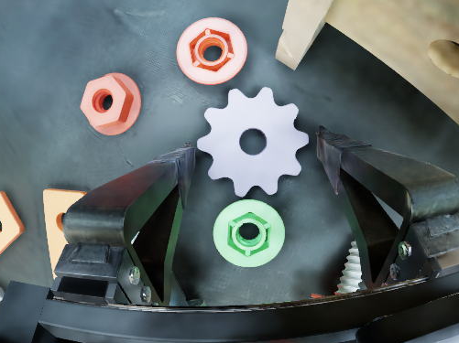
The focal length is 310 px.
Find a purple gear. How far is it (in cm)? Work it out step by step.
Position in the image: (226, 127)
Opposite edges: (197, 145), (308, 138)
Span in pixels = sqrt((308 - 197)**2 + (145 - 138)**2) = 111 px
Real span ~ 5.4 cm
Depth = focal length * real span / span in pixels = 310 * 5.4 / 111 = 15.1 cm
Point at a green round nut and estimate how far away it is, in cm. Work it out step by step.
Position in the image: (267, 220)
Opposite edges: (213, 233), (284, 233)
Span in pixels = 284 - 213 = 71 px
Real span ~ 3.4 cm
Depth = focal length * real span / span in pixels = 310 * 3.4 / 71 = 14.8 cm
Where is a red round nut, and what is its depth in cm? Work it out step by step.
Position in the image: (203, 29)
Opposite edges: (176, 51), (247, 51)
Span in pixels = 247 - 176 = 71 px
Real span ~ 3.4 cm
Depth = focal length * real span / span in pixels = 310 * 3.4 / 71 = 14.8 cm
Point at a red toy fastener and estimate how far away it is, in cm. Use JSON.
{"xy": [109, 82], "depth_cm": 14.3}
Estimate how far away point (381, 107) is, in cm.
15.3
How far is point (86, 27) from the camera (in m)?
0.158
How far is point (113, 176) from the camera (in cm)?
15.6
